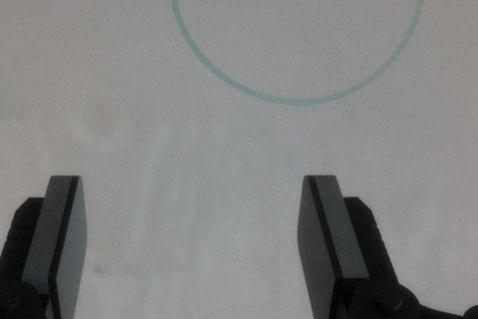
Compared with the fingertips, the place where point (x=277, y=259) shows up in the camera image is lower.
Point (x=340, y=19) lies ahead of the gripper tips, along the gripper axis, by 7.3in.
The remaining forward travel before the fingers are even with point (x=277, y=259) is 5.3in.
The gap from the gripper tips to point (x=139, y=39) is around 7.4in.
